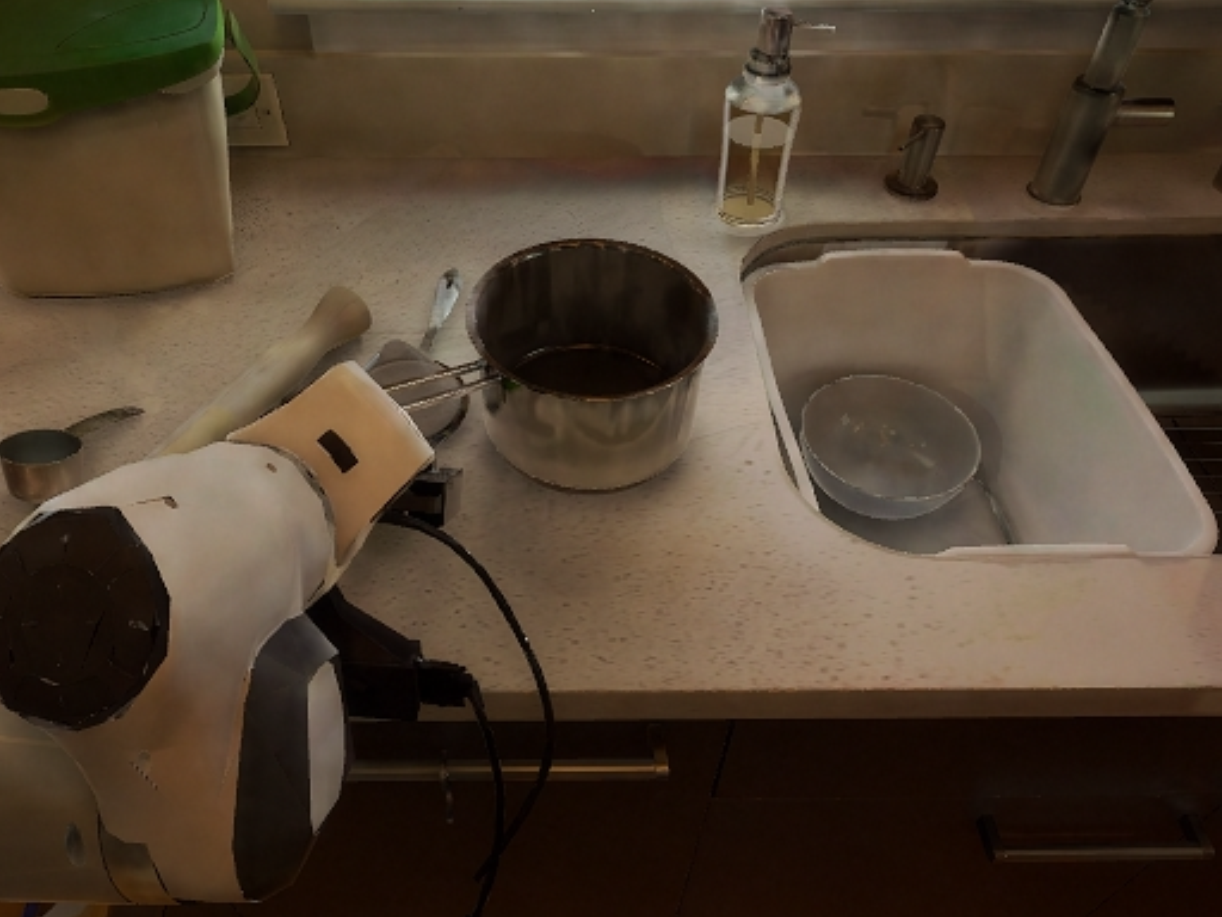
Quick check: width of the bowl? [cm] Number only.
17
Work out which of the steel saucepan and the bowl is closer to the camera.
steel saucepan
